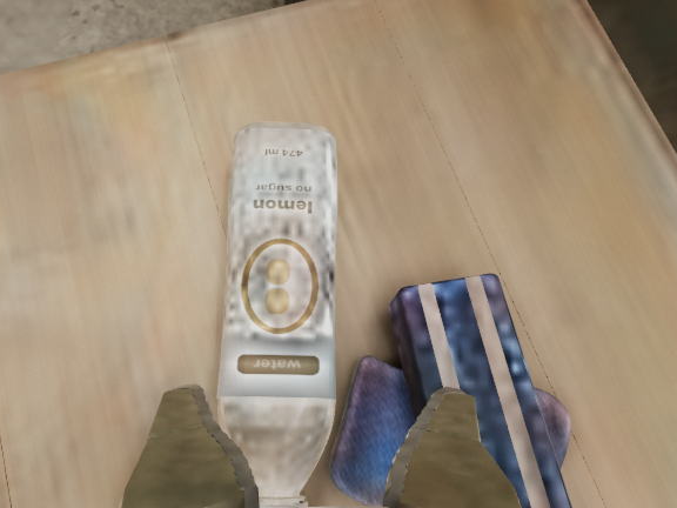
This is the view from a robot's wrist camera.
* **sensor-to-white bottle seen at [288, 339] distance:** 27.1 cm
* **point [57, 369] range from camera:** 31.1 cm
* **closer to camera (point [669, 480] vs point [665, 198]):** Point [669, 480]
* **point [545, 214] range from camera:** 36.7 cm
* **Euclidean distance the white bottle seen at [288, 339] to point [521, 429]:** 11.8 cm
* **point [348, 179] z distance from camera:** 36.3 cm
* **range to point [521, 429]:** 27.2 cm
